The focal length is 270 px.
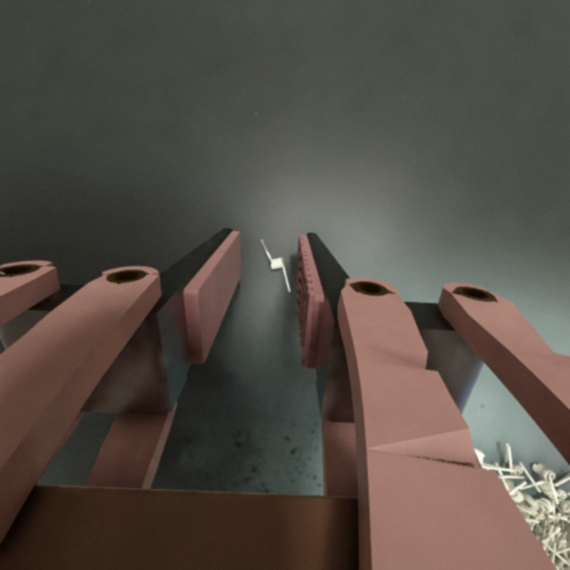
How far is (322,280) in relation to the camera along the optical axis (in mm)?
63

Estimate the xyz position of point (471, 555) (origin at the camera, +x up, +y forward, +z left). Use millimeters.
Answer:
(-14, 14, -10)

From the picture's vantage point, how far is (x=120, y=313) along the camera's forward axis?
0.035 metres

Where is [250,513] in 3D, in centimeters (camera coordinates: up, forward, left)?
(-1.7, 2.0, 0.2)

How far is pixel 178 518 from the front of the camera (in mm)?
19

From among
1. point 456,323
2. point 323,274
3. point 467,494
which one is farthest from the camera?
point 323,274

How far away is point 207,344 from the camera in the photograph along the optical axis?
0.214 feet

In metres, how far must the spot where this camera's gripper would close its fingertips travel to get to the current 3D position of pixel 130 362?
0.071

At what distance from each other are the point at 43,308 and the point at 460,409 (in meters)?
0.075

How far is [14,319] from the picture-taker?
0.144ft

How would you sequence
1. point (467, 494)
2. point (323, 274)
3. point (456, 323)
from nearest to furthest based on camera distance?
point (467, 494) → point (456, 323) → point (323, 274)

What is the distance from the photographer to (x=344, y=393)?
50mm

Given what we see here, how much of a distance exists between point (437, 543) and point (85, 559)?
21mm

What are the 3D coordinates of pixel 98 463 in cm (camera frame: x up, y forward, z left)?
(-2.9, 4.4, 3.0)

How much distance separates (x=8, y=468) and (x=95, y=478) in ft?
0.105

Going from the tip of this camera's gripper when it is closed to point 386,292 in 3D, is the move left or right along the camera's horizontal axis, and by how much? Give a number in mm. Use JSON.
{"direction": "right", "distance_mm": 24}

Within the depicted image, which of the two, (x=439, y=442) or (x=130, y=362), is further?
(x=130, y=362)

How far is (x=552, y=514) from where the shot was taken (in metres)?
0.112

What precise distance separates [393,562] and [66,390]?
0.027 metres

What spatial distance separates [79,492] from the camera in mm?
20

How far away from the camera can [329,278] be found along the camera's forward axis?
0.064 meters

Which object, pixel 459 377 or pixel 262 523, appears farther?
pixel 459 377

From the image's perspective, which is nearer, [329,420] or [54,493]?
[54,493]

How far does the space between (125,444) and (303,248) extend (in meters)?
0.066

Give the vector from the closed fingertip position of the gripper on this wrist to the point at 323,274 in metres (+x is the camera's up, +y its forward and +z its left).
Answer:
(-0.009, -0.044, -0.016)

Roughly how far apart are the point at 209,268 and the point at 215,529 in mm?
55
